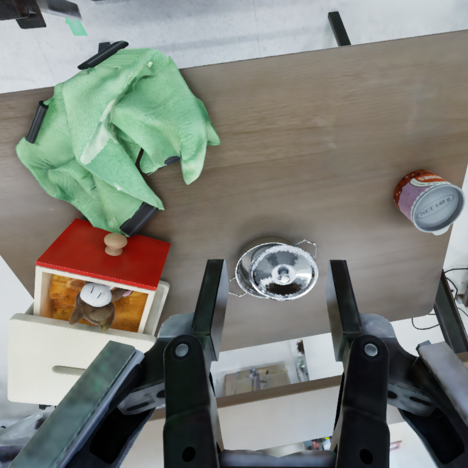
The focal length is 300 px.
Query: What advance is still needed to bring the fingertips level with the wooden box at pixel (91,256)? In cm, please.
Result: ~13.6 cm
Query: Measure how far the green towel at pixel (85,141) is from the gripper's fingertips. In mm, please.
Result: ~247 mm
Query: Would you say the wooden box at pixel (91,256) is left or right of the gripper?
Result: Left
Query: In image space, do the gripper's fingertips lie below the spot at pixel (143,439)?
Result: No
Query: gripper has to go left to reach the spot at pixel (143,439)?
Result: Yes
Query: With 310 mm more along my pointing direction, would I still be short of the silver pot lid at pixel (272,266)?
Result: No
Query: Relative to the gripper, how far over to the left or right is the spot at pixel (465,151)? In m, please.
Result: Right 0.248 m
